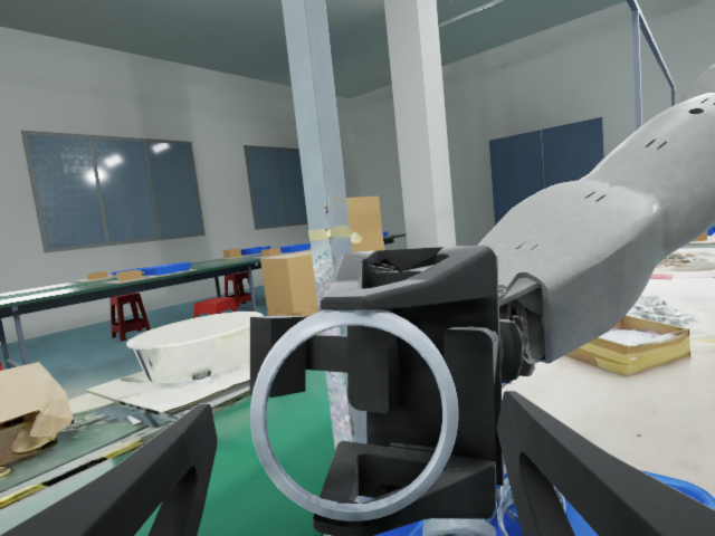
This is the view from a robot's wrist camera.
The camera is separated from the grey ring at 446,446 by 11.8 centimetres.
Ranking the spot at 266,480 and the grey metal post at 312,68 by depth, the farther comes out as the spot at 266,480.
The yellow cardboard box at 608,357 lies at roughly 75.5 centimetres from the camera.
